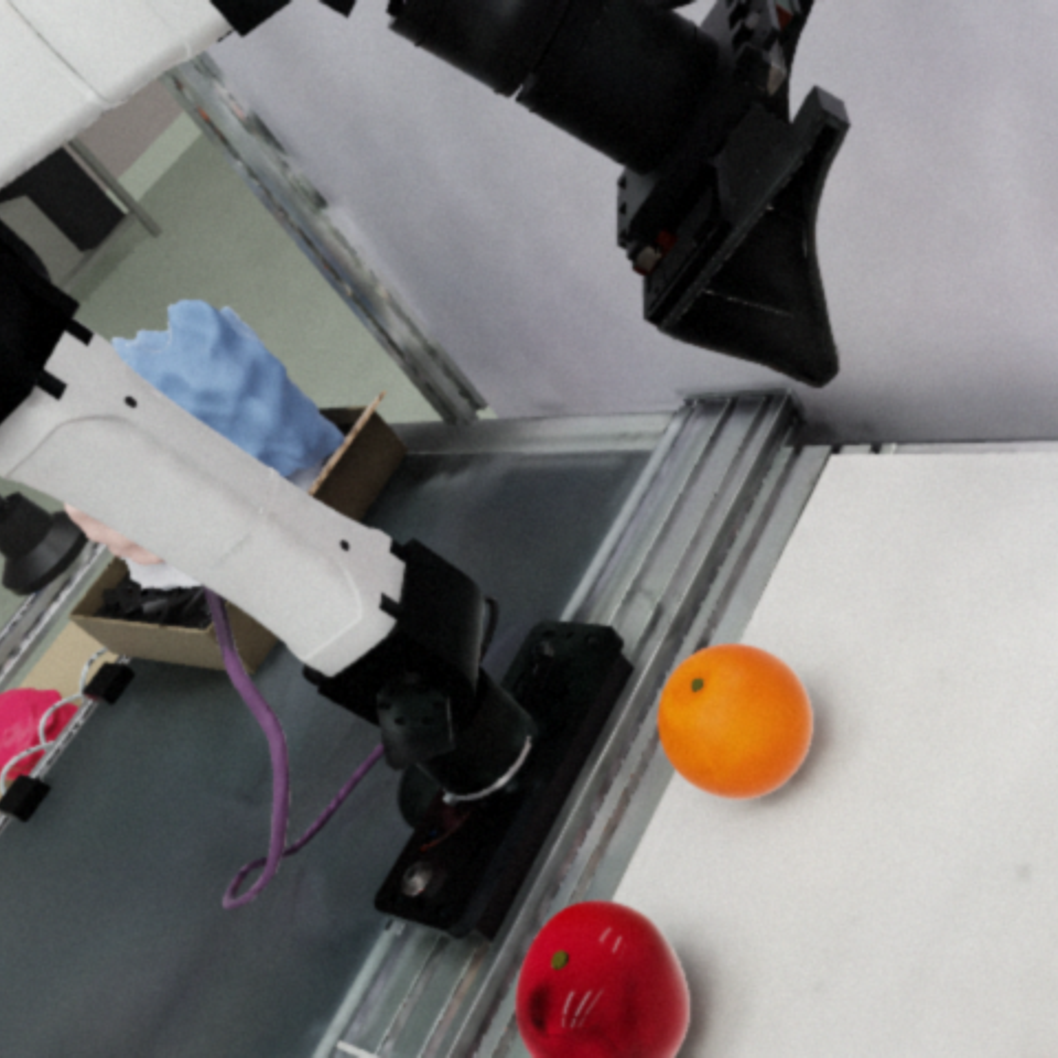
Prompt: Ignore everything else; how wide is the orange in centimeters? Round it. Tell me briefly.
Response: About 8 centimetres across.

